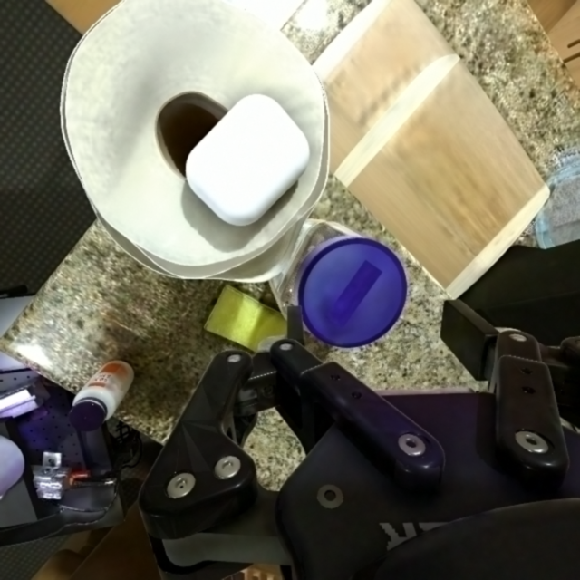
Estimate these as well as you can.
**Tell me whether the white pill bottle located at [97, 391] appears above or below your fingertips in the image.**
below

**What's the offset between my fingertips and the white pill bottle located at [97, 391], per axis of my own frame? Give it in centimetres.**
28.0 cm to the left; 18.2 cm down; 16.0 cm forward

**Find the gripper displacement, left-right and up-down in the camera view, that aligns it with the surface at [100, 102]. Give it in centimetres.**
13.4 cm to the left; 10.1 cm up

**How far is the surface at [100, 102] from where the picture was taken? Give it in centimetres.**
15.5 cm

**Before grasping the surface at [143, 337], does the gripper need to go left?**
yes

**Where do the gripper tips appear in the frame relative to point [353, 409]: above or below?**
above

